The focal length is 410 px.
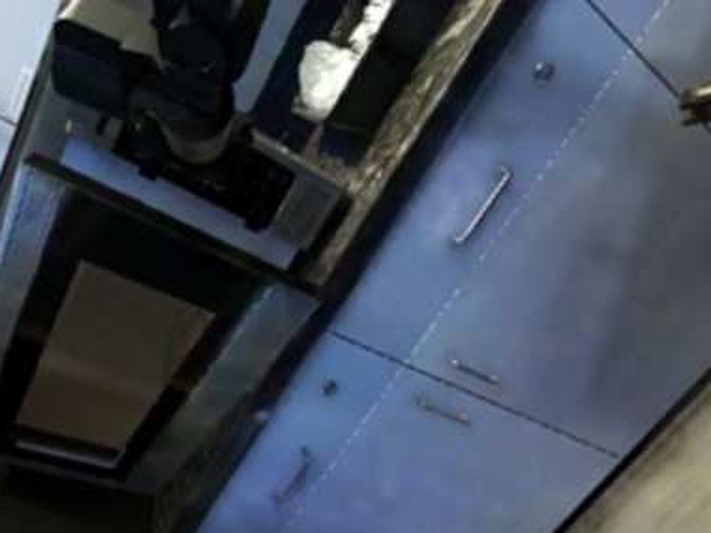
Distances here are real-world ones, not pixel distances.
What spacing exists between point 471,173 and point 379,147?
121 millimetres

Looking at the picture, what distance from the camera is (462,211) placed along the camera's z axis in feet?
1.92

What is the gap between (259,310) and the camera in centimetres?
45.3

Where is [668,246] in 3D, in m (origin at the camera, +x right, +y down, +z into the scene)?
(0.465, -0.029, 0.750)

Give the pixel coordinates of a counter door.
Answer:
[620, 297]

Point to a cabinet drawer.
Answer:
[539, 121]

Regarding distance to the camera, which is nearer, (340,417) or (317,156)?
(340,417)

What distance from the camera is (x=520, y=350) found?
0.72 meters

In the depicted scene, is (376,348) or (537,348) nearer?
(376,348)

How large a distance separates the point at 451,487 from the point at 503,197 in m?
0.54

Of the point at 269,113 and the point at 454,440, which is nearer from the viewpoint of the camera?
the point at 454,440

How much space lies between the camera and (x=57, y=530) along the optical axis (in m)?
0.55

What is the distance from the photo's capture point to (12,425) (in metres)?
0.48

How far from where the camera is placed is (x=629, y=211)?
692 mm

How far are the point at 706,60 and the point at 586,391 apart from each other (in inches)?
20.48

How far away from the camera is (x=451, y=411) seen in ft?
2.37

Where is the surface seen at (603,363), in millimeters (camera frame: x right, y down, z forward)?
(408, 169, 806)

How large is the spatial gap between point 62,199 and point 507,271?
1.894ft

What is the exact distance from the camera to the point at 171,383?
0.49 meters
